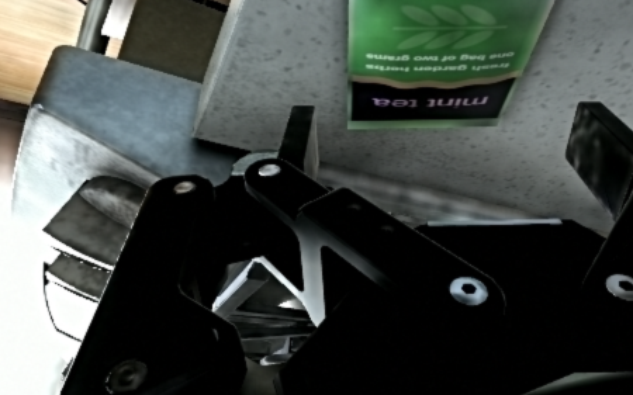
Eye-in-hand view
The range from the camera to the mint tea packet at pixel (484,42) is 0.158 m.
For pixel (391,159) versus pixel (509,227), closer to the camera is pixel (509,227).
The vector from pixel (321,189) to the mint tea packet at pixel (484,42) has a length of 0.095 m.
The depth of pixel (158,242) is 0.094 m.
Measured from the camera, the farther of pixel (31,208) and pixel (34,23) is pixel (34,23).
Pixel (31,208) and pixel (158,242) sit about 0.271 m from each other.
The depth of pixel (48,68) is 0.228 m.
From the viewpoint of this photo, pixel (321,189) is 0.105 m away.
